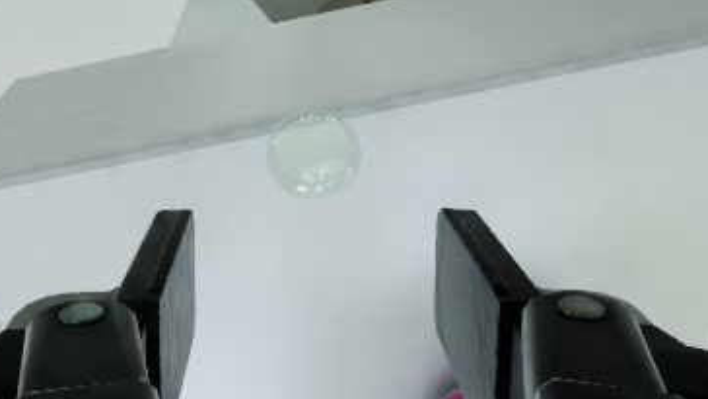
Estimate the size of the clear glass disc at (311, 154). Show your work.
Actual span ~ 1.9 cm
Opposite edges: (266, 154), (361, 154)
Span in pixels = 361 - 266 = 95 px
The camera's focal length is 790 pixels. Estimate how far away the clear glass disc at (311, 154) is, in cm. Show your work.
Depth = focal length * actual span / span in pixels = 790 * 1.9 / 95 = 15.8 cm
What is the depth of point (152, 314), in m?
0.093
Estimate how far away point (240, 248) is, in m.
0.171
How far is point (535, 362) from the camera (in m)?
0.075
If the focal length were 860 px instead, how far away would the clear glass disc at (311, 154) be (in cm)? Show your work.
Depth = focal length * actual span / span in pixels = 860 * 1.9 / 95 = 17.2 cm
